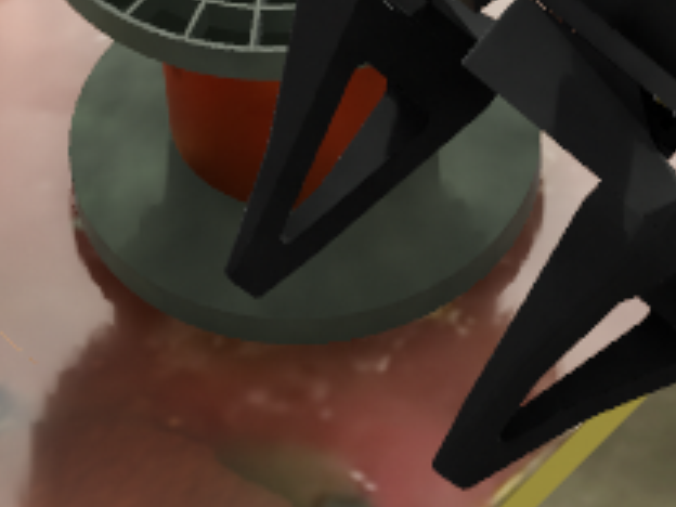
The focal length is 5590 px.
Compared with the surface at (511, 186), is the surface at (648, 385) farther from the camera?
no
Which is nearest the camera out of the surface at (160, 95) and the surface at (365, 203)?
the surface at (365, 203)
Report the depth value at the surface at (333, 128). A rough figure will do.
5 feet
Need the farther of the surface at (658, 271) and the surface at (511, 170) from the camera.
the surface at (511, 170)
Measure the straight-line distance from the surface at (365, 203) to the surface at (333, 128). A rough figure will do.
1 foot
